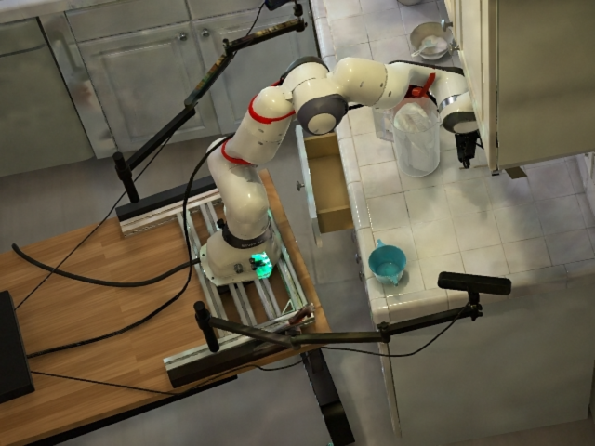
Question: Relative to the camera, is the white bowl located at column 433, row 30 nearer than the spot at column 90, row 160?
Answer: yes

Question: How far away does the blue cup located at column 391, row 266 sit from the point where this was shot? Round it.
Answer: ~11 ft

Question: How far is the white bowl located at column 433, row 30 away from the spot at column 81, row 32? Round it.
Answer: ~4 ft

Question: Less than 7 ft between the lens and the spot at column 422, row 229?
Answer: no

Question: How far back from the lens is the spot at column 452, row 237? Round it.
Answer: ~11 ft

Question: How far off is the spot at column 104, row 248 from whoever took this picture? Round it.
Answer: ~12 ft

